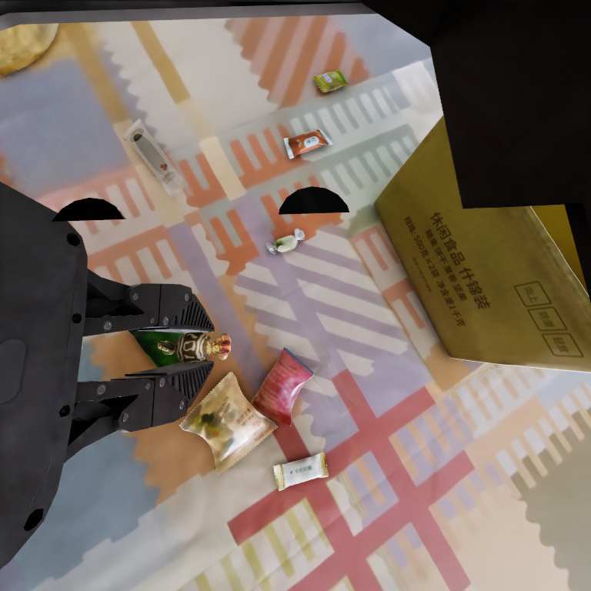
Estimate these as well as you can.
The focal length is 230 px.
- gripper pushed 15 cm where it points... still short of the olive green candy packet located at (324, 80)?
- no
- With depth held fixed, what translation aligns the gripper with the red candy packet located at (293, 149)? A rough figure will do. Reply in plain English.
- Depth aside, aligning with the red candy packet located at (293, 149) needs a move of 8 cm to the right and 26 cm up.
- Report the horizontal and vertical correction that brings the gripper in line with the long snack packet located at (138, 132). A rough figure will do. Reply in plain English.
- Getting the TCP in line with the long snack packet located at (138, 132) takes 12 cm to the left and 26 cm up.
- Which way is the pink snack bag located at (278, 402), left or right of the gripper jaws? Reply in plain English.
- To line up with the pink snack bag located at (278, 402), the gripper must shift right.
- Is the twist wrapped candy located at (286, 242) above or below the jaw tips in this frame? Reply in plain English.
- The twist wrapped candy located at (286, 242) appears above the jaw tips in the frame.
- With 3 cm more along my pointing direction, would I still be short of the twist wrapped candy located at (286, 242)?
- yes
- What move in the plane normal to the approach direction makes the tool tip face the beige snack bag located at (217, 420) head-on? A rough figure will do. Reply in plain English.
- The sideways and vertical offset from the gripper's axis to the beige snack bag located at (217, 420) is 0 cm to the right and 7 cm down.
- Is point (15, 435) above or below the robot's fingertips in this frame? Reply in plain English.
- In the frame, point (15, 435) is below the robot's fingertips.
